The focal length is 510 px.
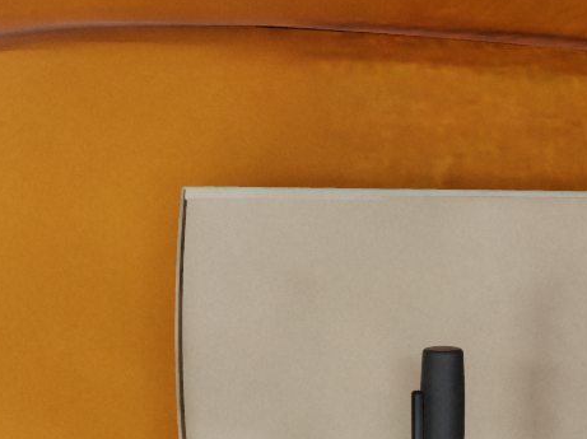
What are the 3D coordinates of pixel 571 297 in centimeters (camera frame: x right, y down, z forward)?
(12.3, 3.7, 20.5)

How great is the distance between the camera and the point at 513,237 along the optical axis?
21.5cm

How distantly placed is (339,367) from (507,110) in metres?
0.179

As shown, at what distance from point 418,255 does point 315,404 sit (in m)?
0.087

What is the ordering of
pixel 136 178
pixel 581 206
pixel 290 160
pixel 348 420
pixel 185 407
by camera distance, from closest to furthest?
pixel 581 206, pixel 348 420, pixel 185 407, pixel 290 160, pixel 136 178

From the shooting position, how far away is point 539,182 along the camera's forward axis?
0.268m

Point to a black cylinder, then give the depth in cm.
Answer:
(431, 411), 14.8 cm

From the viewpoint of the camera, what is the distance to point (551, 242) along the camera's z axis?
0.210 m

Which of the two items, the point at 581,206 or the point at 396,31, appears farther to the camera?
the point at 396,31

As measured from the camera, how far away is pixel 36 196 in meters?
0.364

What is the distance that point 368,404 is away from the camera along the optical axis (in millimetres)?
226

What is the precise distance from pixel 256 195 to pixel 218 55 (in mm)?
142

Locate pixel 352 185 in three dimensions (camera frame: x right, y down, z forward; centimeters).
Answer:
(3.4, -2.0, 29.5)

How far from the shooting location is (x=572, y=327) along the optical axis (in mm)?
203

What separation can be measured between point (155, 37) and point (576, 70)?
0.998ft

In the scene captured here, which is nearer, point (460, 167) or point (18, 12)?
point (460, 167)

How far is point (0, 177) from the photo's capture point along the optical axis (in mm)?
380

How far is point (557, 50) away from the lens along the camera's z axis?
11.21 inches
